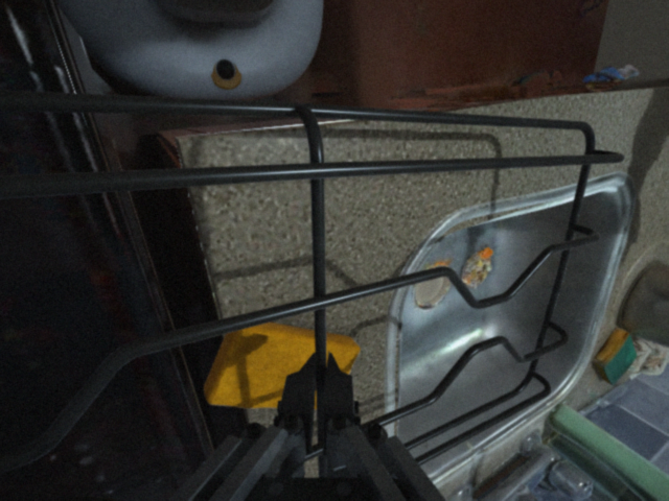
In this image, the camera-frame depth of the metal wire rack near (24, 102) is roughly 10.2 centimeters.
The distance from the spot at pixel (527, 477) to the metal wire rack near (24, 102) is 69.5 centimeters.
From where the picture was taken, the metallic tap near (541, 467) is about 52.8 centimeters away.
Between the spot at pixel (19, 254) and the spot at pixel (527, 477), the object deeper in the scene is the spot at pixel (527, 477).
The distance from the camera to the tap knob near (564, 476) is 50.8 centimeters.
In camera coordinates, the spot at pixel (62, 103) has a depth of 10.6 centimeters.
